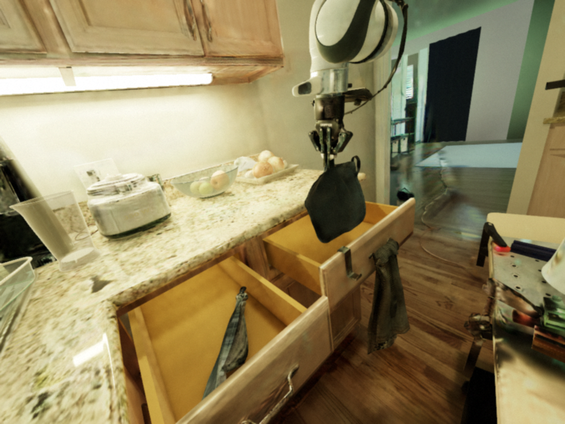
- farther one between the clear plastic container at pixel (73, 251) and the glass bowl at pixel (205, 191): the glass bowl
- direct distance the glass bowl at pixel (205, 191)–the clear plastic container at pixel (73, 251): 0.431 meters
- depth of pixel (249, 173): 1.069 meters
- farther from viewpoint pixel (559, 212) vs the dark grey towel at pixel (383, 311): pixel (559, 212)
- closer: pixel (532, 131) or pixel (101, 202): pixel (101, 202)
